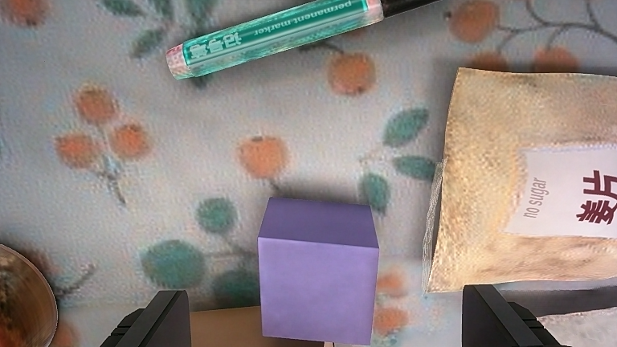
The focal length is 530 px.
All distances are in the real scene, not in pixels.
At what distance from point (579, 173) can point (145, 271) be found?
22.4 cm

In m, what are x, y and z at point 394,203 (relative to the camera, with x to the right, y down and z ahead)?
(0.045, 0.016, 0.276)

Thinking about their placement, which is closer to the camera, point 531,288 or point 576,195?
point 576,195

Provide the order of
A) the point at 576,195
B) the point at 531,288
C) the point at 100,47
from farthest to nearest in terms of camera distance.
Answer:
1. the point at 531,288
2. the point at 100,47
3. the point at 576,195

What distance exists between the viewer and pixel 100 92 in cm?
26.4

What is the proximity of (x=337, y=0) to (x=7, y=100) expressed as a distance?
17.2 centimetres

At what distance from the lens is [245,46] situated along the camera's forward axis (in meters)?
0.237

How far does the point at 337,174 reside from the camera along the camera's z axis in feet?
0.893

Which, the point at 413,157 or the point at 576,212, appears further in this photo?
the point at 413,157

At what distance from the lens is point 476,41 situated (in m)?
0.249

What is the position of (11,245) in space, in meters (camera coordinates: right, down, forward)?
(-0.163, 0.040, 0.293)

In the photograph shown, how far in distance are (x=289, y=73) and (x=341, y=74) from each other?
0.025 meters

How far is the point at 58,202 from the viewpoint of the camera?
0.284m

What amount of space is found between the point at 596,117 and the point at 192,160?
19.0 centimetres

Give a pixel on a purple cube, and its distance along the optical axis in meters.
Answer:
(310, 286), 0.236 meters

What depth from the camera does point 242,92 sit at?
26.0cm

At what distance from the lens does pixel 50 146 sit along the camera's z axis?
10.75 inches

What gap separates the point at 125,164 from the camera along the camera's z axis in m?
0.275
